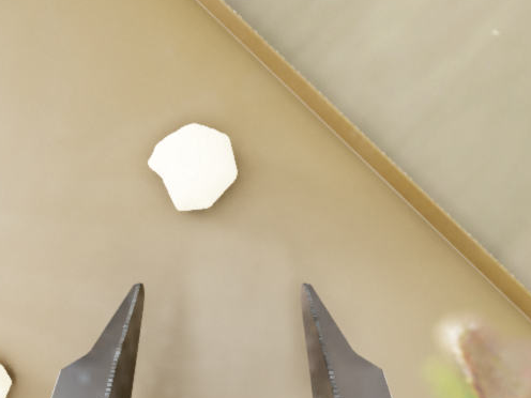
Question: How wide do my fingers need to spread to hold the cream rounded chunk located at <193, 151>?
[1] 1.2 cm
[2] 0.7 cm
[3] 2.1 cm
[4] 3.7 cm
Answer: 4

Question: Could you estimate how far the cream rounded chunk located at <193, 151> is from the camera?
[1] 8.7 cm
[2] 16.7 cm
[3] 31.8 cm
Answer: 2

